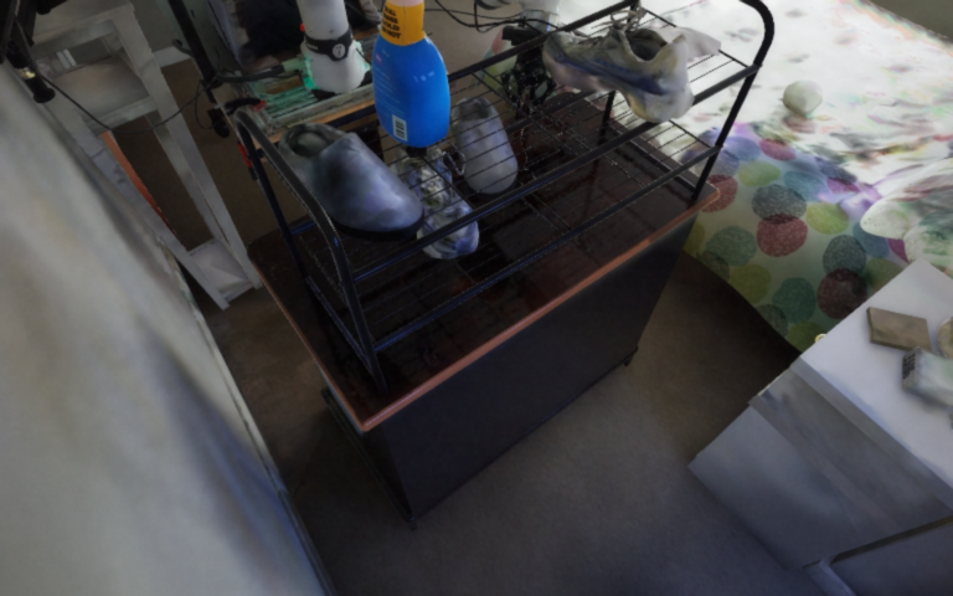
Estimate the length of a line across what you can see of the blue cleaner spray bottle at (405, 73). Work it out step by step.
Actual size: about 10.7 cm
Opposite edges: (372, 73), (446, 73)
Apparent size = 446 - 372 = 74 px
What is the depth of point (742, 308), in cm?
196.8
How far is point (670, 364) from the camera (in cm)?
183.4
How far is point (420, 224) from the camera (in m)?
0.685
